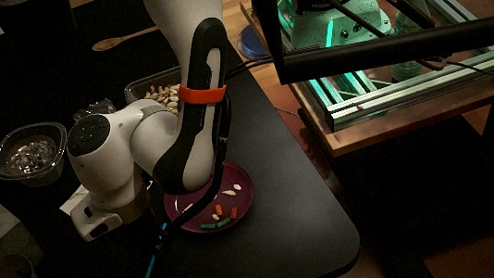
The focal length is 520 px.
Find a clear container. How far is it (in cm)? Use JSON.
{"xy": [12, 139], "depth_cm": 123.6}
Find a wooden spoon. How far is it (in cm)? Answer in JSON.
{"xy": [110, 44], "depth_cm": 152.5}
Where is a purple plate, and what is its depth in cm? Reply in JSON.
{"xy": [232, 173], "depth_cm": 111.9}
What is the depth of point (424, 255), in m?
1.67
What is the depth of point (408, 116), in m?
1.06
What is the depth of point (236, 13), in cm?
273.4
